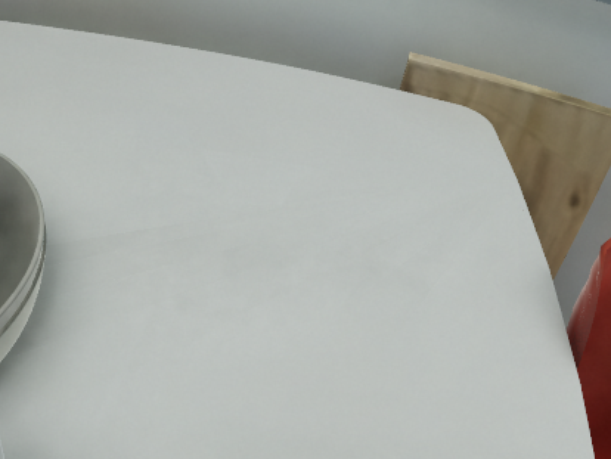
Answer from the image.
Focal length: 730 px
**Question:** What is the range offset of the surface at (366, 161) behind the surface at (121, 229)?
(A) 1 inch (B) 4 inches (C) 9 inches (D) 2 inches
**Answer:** (B)

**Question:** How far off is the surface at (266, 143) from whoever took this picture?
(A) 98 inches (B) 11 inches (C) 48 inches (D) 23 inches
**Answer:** (D)

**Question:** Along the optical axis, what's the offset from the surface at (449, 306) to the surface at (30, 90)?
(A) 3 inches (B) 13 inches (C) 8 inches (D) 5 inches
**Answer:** (D)

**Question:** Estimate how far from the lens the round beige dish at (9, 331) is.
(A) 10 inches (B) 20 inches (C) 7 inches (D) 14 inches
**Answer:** (D)

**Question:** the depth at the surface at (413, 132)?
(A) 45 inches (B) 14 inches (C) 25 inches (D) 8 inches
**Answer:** (C)

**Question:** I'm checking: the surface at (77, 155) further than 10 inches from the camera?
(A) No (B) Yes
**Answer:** (B)

